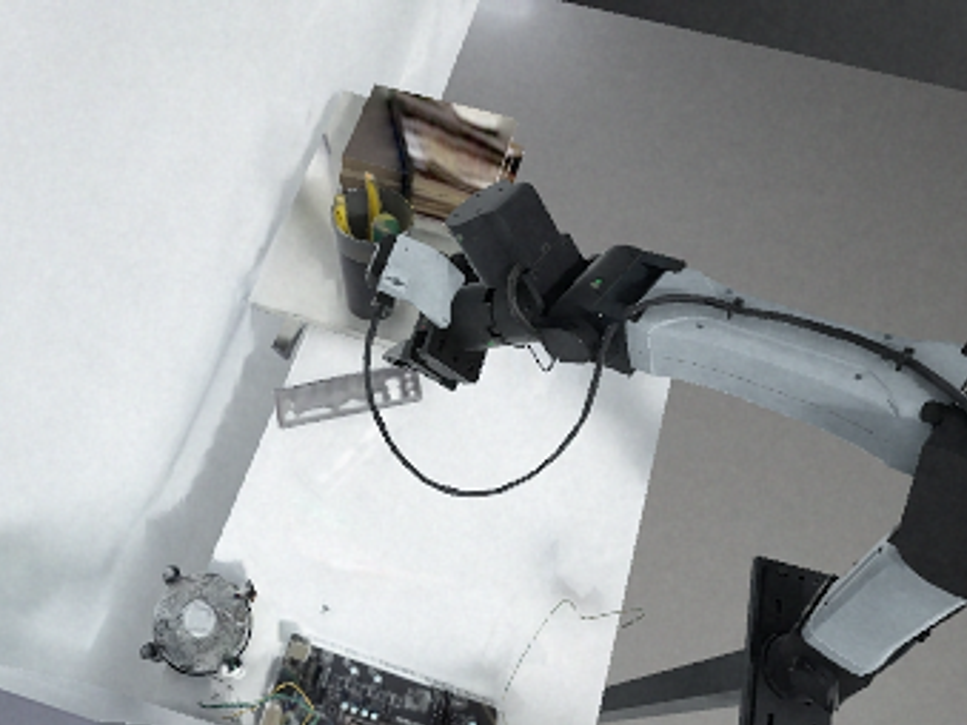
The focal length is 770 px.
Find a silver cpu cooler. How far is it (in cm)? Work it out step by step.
Pixel: (203, 600)
Edges: (189, 675), (209, 574)
Apparent span = sqrt((209 - 189)^2 + (675 - 574)^2) = 103 px
Real span ≈ 9.4 cm
Depth = focal length * real span / apparent span = 770 * 9.4 / 103 = 70.3 cm
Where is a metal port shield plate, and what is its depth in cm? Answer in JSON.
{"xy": [329, 392], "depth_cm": 87.3}
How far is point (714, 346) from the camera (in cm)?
47.2
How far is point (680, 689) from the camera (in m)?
0.968
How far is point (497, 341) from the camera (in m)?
0.634
